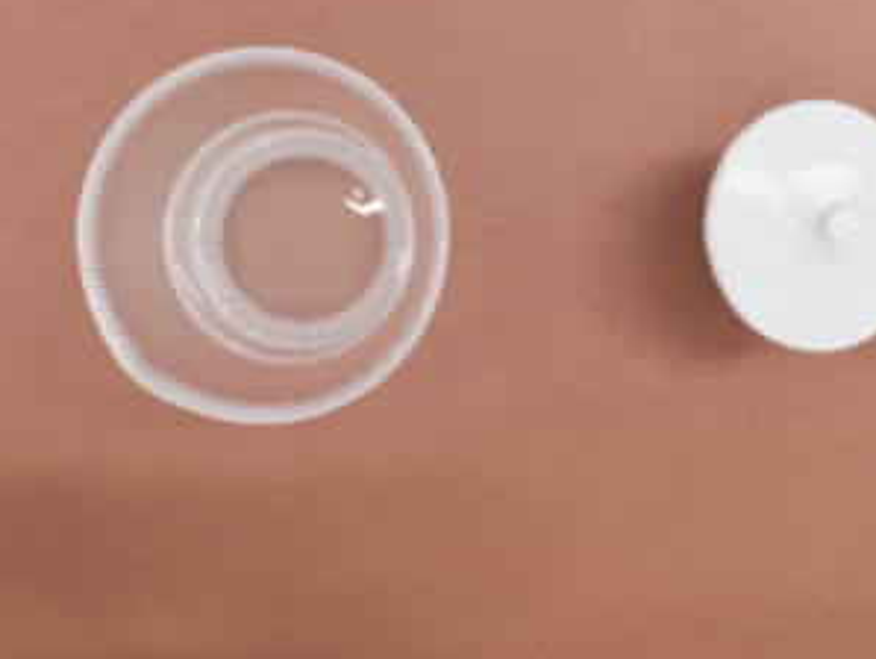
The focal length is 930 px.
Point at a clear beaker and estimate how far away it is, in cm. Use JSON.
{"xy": [266, 183], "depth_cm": 18.5}
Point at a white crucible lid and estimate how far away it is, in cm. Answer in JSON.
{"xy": [859, 204], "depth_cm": 17.1}
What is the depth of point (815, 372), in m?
0.212
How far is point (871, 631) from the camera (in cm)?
21.1
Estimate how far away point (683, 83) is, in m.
0.213
